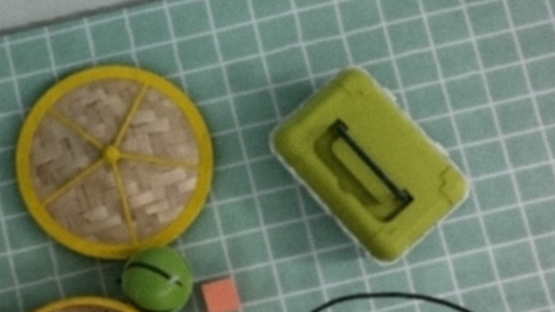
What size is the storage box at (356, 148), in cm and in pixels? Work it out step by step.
True size ≈ 18.7 cm
Endpoints: (309, 97), (431, 230)
Size in pixels = √((431 - 309)² + (230 - 97)²) = 180 px
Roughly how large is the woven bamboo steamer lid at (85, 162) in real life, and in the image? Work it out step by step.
True size ≈ 21.8 cm
Endpoints: (16, 162), (212, 162)
Size in pixels = 212 - 16 = 196 px
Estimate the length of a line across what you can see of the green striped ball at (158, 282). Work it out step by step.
True size ≈ 7.5 cm
Endpoints: (132, 256), (182, 306)
Size in pixels = √((182 - 132)² + (306 - 256)²) = 71 px
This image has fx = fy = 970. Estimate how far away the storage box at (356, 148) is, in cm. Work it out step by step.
Depth = focal length × true size / size in pixels = 970 × 18.7 / 180 = 100.8 cm
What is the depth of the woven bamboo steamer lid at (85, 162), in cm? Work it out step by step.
Depth = focal length × true size / size in pixels = 970 × 21.8 / 196 = 107.9 cm
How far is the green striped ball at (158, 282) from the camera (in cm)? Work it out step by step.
Depth = focal length × true size / size in pixels = 970 × 7.5 / 71 = 102.5 cm
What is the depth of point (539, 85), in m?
1.094
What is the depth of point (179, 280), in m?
1.013
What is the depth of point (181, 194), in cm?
107.0
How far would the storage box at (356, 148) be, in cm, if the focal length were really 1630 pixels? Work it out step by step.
Depth = focal length × true size / size in pixels = 1630 × 18.7 / 180 = 169.3 cm
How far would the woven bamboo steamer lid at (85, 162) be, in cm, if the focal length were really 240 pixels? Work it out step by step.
Depth = focal length × true size / size in pixels = 240 × 21.8 / 196 = 26.7 cm
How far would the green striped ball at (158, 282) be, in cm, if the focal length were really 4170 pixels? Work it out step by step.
Depth = focal length × true size / size in pixels = 4170 × 7.5 / 71 = 440.5 cm
